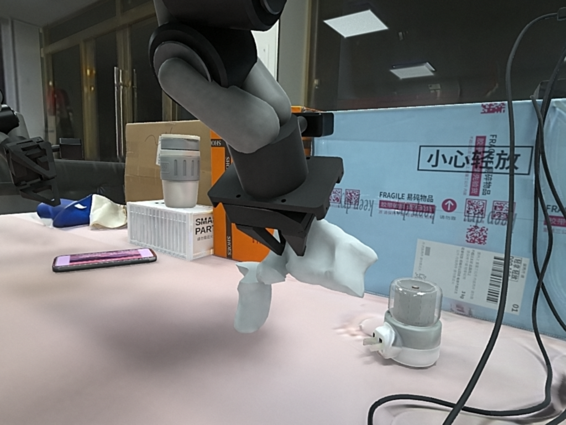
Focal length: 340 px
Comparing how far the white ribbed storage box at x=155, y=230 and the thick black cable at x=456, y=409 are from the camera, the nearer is the thick black cable.
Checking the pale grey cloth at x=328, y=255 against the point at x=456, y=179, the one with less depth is the pale grey cloth at x=328, y=255.
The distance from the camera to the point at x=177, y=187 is 68 centimetres.
